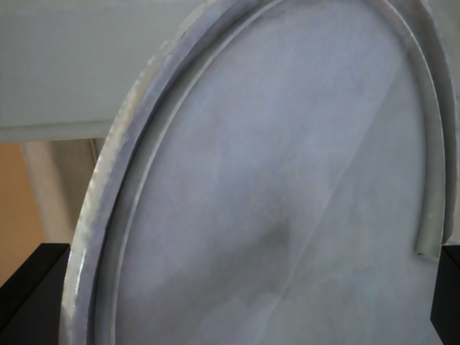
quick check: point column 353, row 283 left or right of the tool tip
right

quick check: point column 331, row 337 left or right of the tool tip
right

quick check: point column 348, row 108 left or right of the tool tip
right

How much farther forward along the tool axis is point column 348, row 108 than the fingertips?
2.5 cm

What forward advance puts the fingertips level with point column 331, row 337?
2.2 cm

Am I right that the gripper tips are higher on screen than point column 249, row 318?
yes

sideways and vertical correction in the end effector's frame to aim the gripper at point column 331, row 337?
right 2.6 cm; down 4.4 cm

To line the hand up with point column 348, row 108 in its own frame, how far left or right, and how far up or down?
right 2.7 cm; up 3.5 cm

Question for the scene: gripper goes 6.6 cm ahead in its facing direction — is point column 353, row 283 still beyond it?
no

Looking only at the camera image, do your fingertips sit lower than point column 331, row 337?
no

